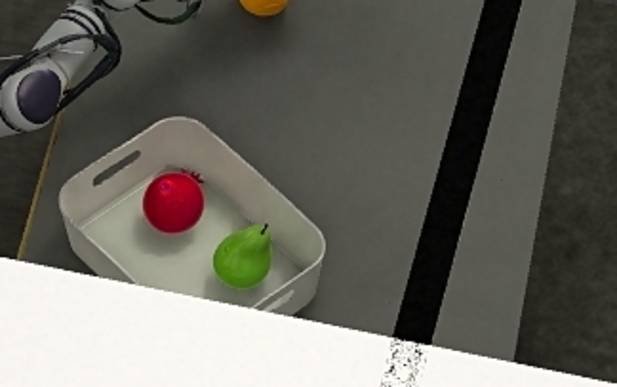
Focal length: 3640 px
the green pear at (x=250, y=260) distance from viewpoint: 4.36 m
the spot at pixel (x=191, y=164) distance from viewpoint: 4.51 m
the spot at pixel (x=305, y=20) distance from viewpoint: 4.66 m
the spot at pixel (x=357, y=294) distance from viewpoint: 4.41 m
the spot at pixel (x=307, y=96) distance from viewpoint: 4.59 m
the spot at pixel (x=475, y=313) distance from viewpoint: 4.40 m
